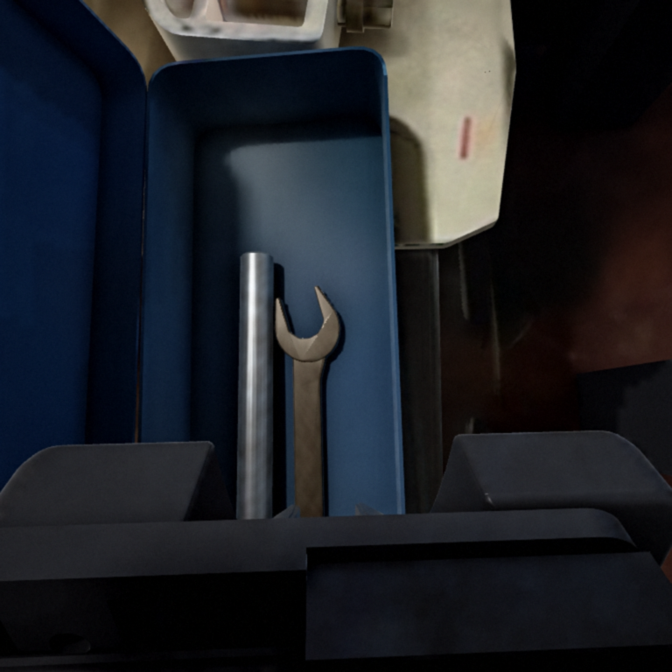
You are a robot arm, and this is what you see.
Estimate how far from the lens the open end wrench near (304,416) is. [cm] No need to be exact. Answer in JSON.
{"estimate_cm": 19}
Estimate how far from the lens the silver metal rod near (252,387) is. [cm] No need to be exact. Answer in JSON.
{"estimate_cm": 19}
Estimate how far from the lens the spot at (365,292) is. [cm] No need to be exact. Answer in JSON.
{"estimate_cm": 20}
Estimate how far from the lens the spot at (498,78) is. [cm] No need to be exact. Answer in JSON.
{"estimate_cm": 21}
